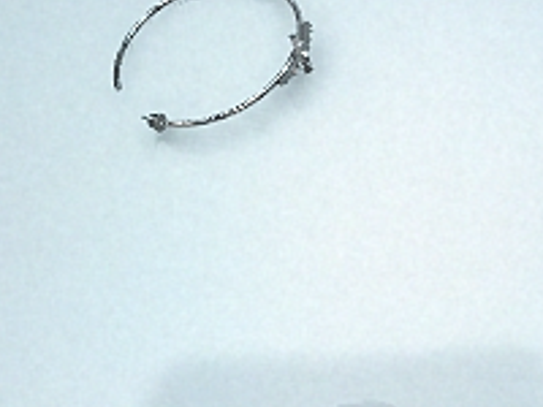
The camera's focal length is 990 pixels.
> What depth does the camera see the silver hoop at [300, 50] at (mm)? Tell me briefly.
Along the camera's viewing axis, the silver hoop at [300, 50] is 254 mm out.
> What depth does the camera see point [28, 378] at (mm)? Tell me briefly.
Along the camera's viewing axis, point [28, 378] is 234 mm out.
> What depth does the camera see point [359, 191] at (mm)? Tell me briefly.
Along the camera's viewing axis, point [359, 191] is 239 mm out.
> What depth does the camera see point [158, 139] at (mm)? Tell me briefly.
Along the camera's viewing axis, point [158, 139] is 262 mm out.
